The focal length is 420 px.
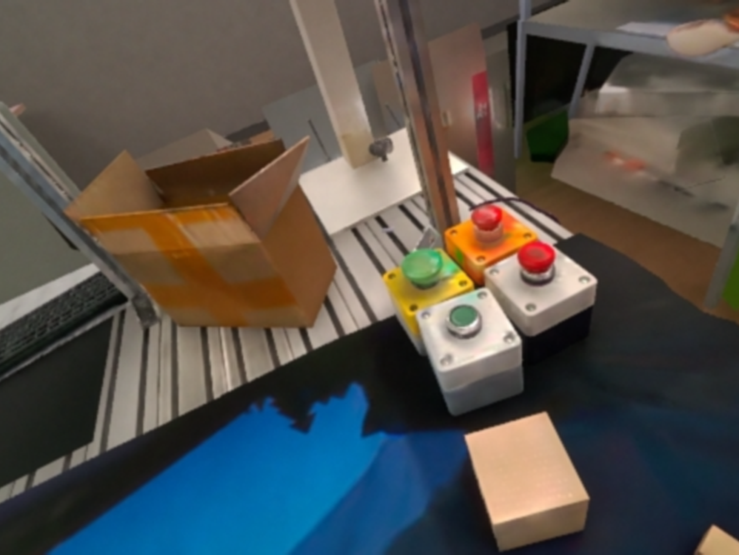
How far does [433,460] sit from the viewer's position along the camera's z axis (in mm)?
345

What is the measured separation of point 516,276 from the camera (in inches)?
14.40

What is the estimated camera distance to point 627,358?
357mm

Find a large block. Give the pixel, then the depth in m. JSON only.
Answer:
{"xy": [530, 497], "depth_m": 0.253}

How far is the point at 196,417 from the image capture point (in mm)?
448

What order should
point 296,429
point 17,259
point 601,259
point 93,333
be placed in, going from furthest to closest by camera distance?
point 17,259 > point 93,333 > point 601,259 > point 296,429

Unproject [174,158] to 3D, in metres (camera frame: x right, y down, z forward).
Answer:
(-0.714, -0.438, 1.549)

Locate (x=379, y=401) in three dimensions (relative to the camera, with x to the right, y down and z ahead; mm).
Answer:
(10, 119, 399)

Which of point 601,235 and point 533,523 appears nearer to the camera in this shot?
point 533,523

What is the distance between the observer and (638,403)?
32.8 cm

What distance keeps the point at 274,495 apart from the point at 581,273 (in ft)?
1.063

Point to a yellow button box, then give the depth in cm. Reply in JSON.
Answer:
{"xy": [419, 289], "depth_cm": 39.8}

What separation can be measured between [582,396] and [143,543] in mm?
396

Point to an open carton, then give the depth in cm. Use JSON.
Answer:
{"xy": [202, 218], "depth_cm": 40.0}

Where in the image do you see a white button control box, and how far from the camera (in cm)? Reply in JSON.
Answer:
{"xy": [468, 322], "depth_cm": 32.9}

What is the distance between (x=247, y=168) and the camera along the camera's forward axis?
18.72 inches

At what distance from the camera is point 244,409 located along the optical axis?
438mm

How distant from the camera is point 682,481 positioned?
0.932 feet

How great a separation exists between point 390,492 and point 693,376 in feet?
0.861

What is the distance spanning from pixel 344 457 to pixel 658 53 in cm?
140.3

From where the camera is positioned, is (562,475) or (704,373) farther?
(704,373)
